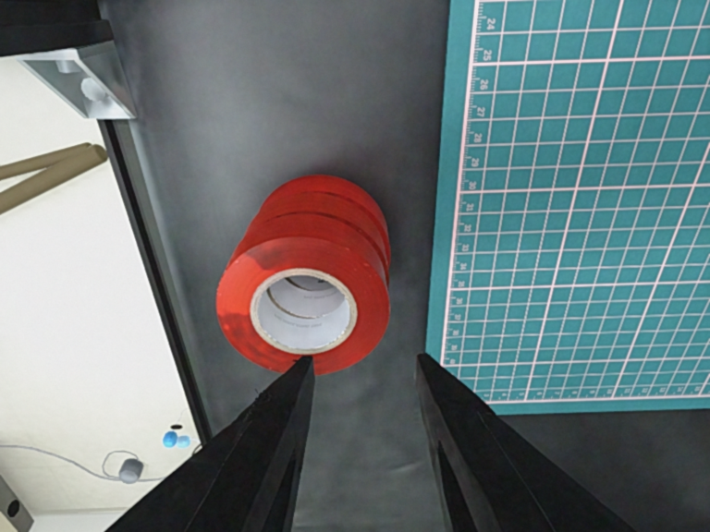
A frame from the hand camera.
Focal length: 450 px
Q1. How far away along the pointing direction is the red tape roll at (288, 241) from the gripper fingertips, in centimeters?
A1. 2.5 cm

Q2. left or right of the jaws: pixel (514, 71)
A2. Right

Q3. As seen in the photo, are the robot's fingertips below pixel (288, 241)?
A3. Yes

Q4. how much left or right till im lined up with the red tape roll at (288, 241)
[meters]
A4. Left by 0.025 m

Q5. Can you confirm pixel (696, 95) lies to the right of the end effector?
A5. Yes

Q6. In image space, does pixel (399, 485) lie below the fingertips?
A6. Yes

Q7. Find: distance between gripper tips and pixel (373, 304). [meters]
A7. 0.025 m

